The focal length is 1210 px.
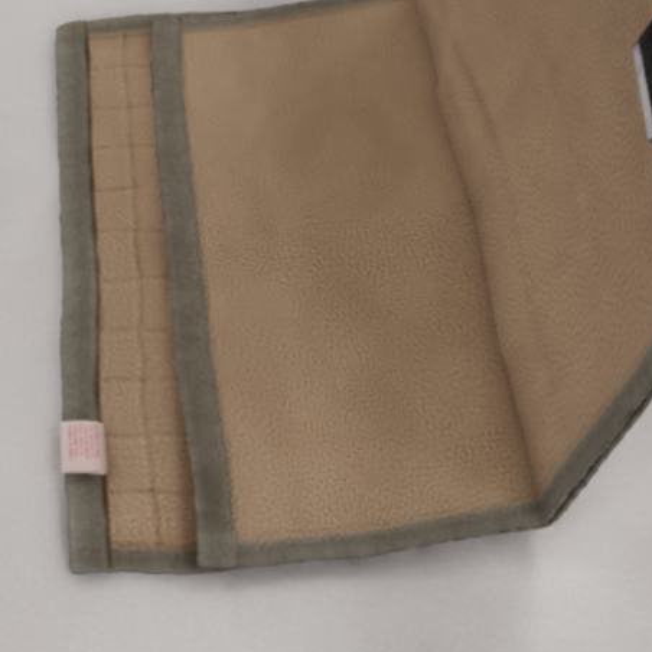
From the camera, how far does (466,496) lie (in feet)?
1.751

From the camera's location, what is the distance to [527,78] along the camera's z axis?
0.545m

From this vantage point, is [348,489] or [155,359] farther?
[155,359]

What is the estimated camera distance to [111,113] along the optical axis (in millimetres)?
653

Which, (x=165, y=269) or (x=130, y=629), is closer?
(x=130, y=629)

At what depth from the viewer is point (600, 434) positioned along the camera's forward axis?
0.468m

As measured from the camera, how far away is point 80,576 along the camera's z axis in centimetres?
51.6

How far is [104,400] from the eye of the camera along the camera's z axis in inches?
21.99

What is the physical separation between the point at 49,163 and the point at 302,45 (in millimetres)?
156

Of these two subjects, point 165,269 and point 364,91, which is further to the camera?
point 364,91

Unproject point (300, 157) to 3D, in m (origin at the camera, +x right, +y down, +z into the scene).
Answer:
(-0.013, -0.088, 0.638)

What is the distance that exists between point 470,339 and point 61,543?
21.0cm

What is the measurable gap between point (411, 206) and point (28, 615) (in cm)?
27.3

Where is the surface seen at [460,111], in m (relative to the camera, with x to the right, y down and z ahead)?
(0.069, -0.109, 0.618)

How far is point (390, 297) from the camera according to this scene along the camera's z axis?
591 mm

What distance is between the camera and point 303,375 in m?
0.569

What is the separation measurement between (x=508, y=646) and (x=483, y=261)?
0.189 metres
